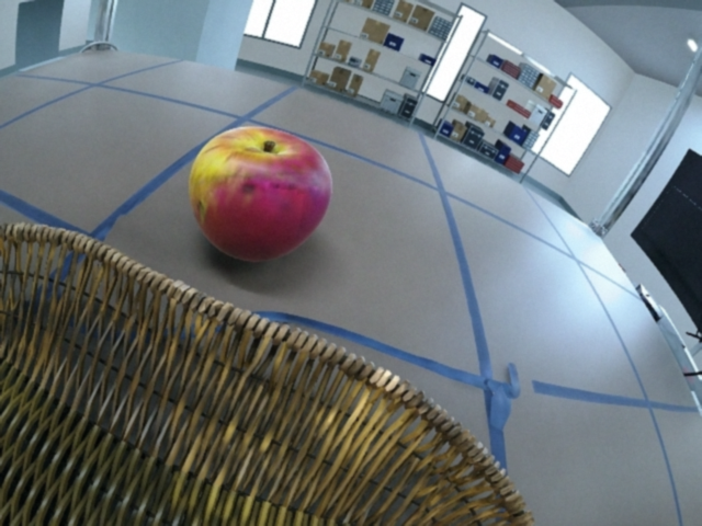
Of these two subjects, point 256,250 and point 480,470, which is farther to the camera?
point 256,250

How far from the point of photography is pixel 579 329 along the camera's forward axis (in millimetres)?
249

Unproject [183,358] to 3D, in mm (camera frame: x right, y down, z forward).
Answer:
(-58, 33, 97)

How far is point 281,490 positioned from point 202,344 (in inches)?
2.71

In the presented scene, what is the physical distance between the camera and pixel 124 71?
347 mm

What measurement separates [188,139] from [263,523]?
0.283 meters

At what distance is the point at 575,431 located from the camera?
154 millimetres

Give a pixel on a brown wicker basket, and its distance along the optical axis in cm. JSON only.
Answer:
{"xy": [253, 504], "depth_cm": 8.2}

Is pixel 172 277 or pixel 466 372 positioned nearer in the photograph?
pixel 172 277

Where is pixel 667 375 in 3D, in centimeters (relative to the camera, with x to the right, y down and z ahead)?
(43.2, 15.4, 26.3)

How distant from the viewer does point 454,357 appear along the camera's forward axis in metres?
0.171

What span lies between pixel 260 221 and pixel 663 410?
429 mm

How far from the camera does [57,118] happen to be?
20.3cm

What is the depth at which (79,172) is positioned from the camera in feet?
0.546

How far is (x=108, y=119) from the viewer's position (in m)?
0.229

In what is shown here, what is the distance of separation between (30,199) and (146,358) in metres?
0.163

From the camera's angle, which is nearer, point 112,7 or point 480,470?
point 480,470

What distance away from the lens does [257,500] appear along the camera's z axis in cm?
8.3
